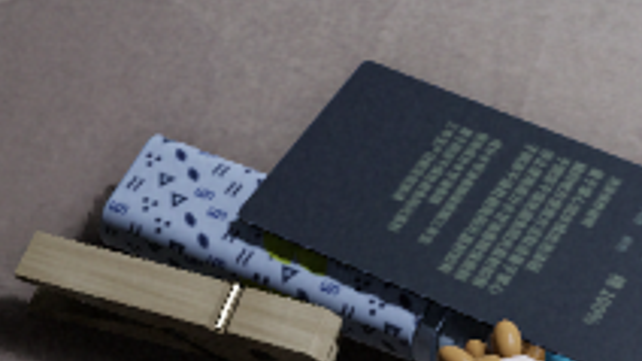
**Question:** distance from point [40, 122] to the wooden clothes peg at [119, 298]? Report lengths in metres.
**Answer:** 0.059 m

**Question:** In this picture, how far from the camera is the wooden clothes peg at [119, 298]? Report lengths in metres.
**Answer:** 0.389 m

**Question:** distance from camera to point [534, 323]? Report lengths in metres.
**Answer:** 0.375 m

